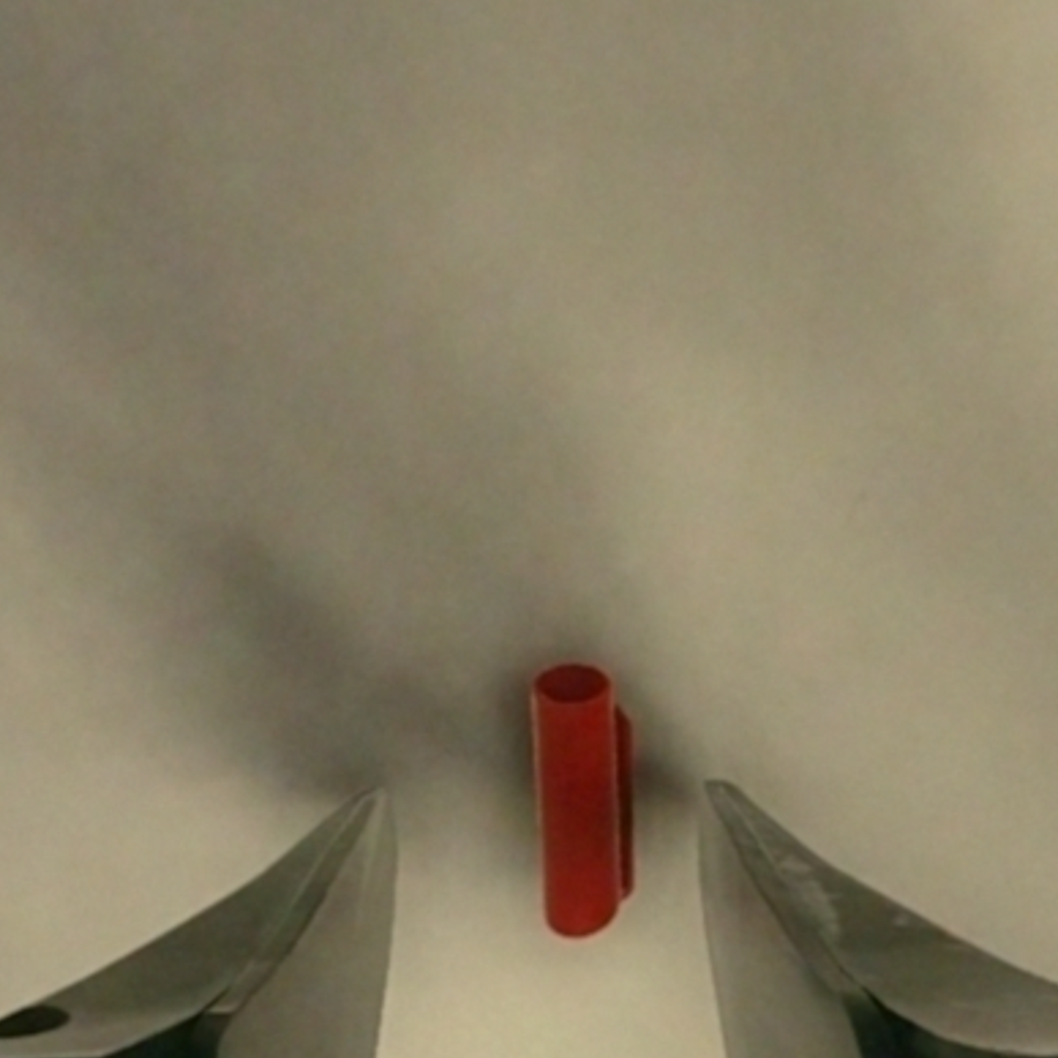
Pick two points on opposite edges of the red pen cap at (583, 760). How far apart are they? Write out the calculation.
Physical size ≈ 4.1 cm
Edges: (579, 662), (592, 935)
Size in the image = √((592 - 579)² + (935 - 662)²) = 273 px
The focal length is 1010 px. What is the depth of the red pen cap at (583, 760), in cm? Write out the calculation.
Distance from the camera = focal length · physical size / size in the image = 1010 · 4.1 / 273 = 15.2 cm
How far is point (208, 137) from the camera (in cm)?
11.3
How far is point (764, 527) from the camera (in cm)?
13.2
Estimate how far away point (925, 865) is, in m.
0.16
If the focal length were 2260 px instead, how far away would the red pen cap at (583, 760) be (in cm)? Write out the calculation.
Distance from the camera = focal length · physical size / size in the image = 2260 · 4.1 / 273 = 33.9 cm
